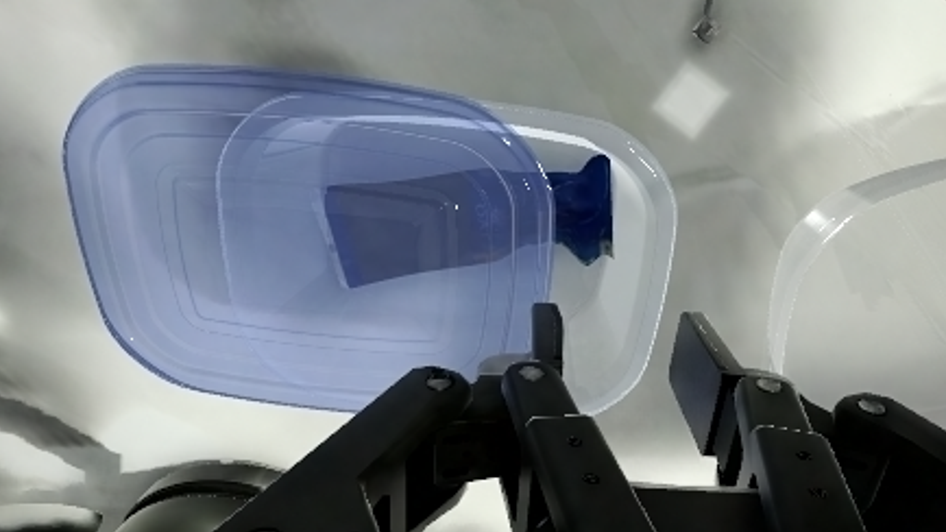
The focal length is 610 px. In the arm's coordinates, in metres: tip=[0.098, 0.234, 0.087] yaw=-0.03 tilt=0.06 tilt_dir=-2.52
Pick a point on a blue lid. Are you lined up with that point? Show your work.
Blue lid: at (267, 177)
Where the gripper would land: (596, 232)
Error right in the picture ≈ -0.111 m
Error up in the picture ≈ 0.027 m
Picture right, in the arm's axes = (cos(yaw), sin(yaw)) = (cos(-0.03), sin(-0.03)) = (1.000, -0.030)
Picture up, in the arm's axes = (-sin(yaw), cos(yaw)) = (0.030, 1.000)
Move = error right × picture right + error up × picture up = -0.111 × (1.000, -0.030) + 0.027 × (0.030, 1.000) = (-0.110, 0.030) m
Goal = tip + move = (0.098, 0.234) + (-0.110, 0.030) = (-0.012, 0.264) m
Length of the move = √((-0.110)² + 0.030²) = 0.114 m
Lined up (within 0.02 m)? 0.114 ≥ 0.02, so no
